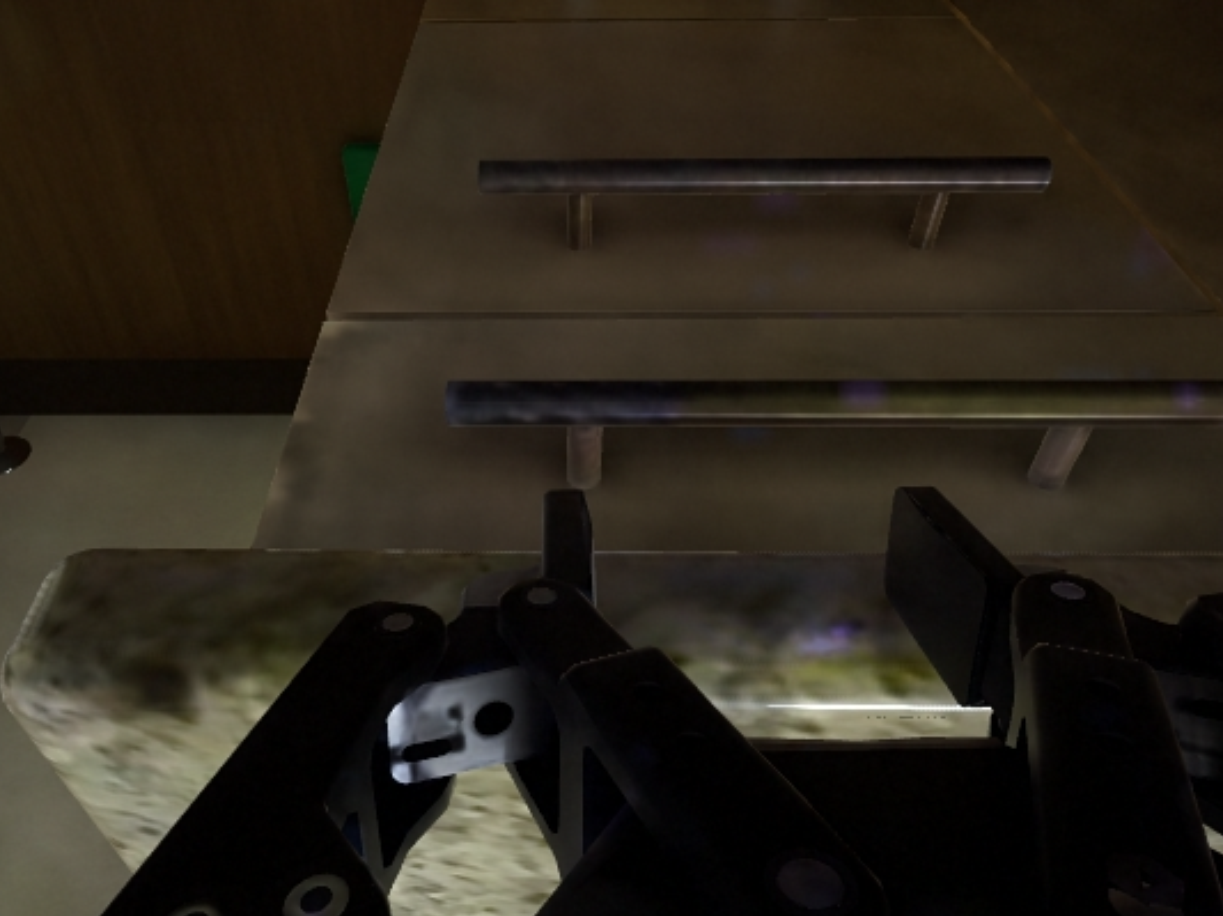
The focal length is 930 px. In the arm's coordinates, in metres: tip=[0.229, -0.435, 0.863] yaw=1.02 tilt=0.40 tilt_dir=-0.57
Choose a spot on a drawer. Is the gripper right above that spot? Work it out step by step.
Drawer: at (531, 226)
Where the gripper would land: above the picture
Gap right in the picture ≈ -0.044 m
Gap up in the picture ≈ -0.051 m
Picture right, in the arm's axes = (cos(yaw), sin(yaw)) = (cos(1.02), sin(1.02)) = (0.523, 0.852)
Picture up, in the arm's axes = (-sin(yaw), cos(yaw)) = (-0.852, 0.523)
Move = gap right × picture right + gap up × picture up = -0.044 × (0.523, 0.852) + (-0.051) × (-0.852, 0.523) = (0.020, -0.064) m
New position = tip + move = (0.229, -0.435) + (0.020, -0.064) = (0.249, -0.499) m
Distance to move = √(0.020² + (-0.064)²) = 0.067 m
Lined up (within 0.02 m)? 0.067 ≥ 0.02, so no
